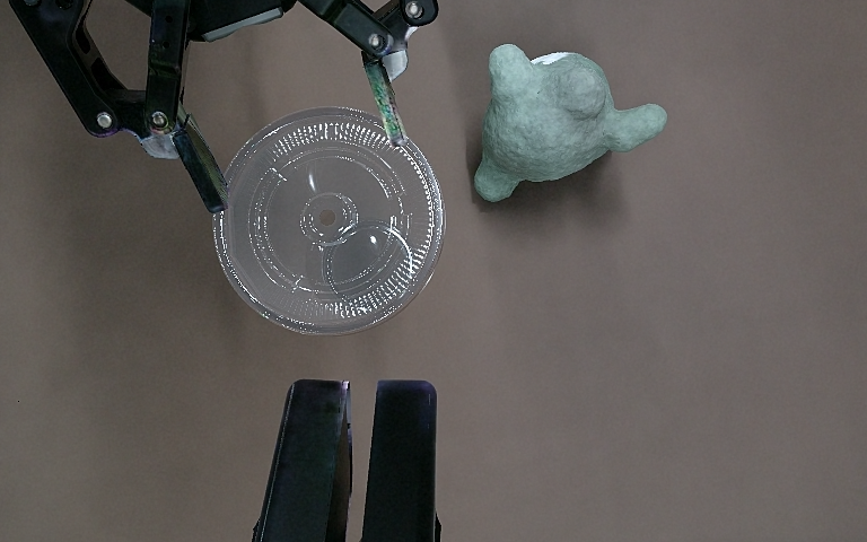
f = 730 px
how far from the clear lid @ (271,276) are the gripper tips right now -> It measures 221 millimeters.
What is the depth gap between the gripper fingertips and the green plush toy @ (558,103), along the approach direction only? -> Estimated 292 millimeters.
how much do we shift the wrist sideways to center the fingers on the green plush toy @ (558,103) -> Roughly 72 millimeters right for the green plush toy @ (558,103).
